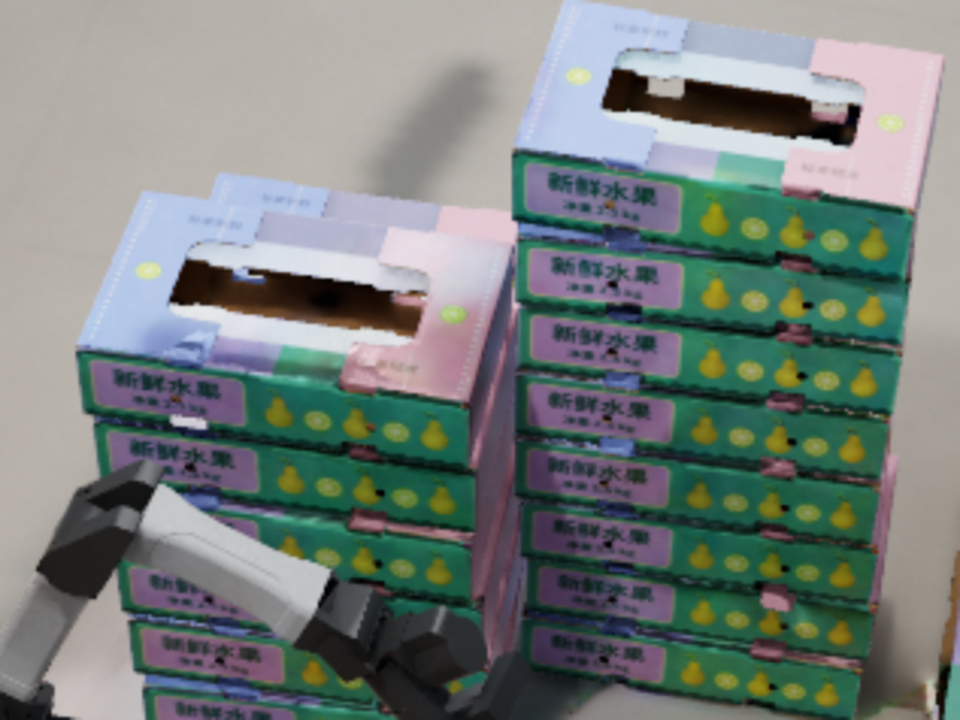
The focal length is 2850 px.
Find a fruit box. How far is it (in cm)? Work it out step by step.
Pixel: (183, 355)
Endpoints: (96, 299), (499, 358)
Size in pixels = √((499 − 96)² + (358 − 299)²) = 407 px
Real size ≈ 40.8 cm
Distance = focal length × real size ÷ size in pixels = 2850 × 40.8 ÷ 407 = 285.7 cm
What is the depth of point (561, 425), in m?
3.04
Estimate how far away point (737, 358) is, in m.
2.94
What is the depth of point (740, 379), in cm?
295.9
